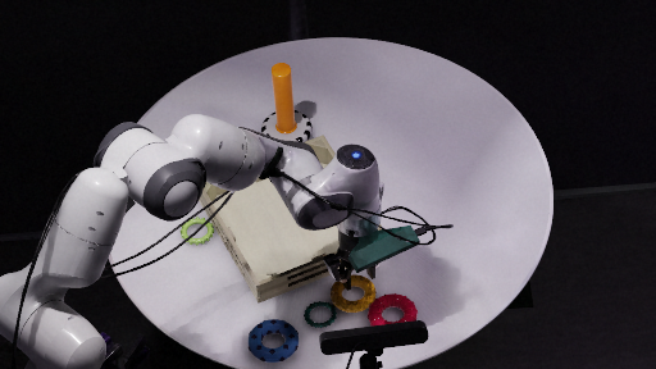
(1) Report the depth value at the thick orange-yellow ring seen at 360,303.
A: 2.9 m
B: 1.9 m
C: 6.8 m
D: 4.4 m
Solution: D: 4.4 m
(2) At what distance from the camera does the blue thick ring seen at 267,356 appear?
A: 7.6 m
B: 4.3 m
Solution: B: 4.3 m
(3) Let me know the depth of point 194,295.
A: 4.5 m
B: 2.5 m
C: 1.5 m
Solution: A: 4.5 m
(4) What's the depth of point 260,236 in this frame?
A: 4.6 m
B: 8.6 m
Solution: A: 4.6 m
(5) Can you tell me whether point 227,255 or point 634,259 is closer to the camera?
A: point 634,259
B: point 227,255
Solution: B: point 227,255
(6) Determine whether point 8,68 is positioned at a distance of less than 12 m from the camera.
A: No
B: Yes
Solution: B: Yes
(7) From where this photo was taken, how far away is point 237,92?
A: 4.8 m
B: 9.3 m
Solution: A: 4.8 m
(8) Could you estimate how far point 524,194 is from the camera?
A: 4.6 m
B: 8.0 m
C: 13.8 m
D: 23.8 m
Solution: A: 4.6 m
